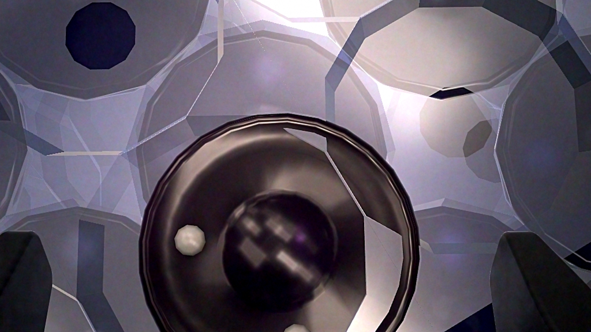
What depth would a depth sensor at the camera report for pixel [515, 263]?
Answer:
About 83 millimeters.
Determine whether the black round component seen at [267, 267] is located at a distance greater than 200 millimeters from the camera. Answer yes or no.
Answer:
No.
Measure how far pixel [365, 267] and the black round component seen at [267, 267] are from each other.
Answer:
About 16 millimeters.
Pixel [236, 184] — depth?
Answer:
About 110 millimeters.
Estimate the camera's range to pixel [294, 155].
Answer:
About 110 millimeters.
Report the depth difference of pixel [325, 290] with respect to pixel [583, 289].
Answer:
About 29 millimeters.
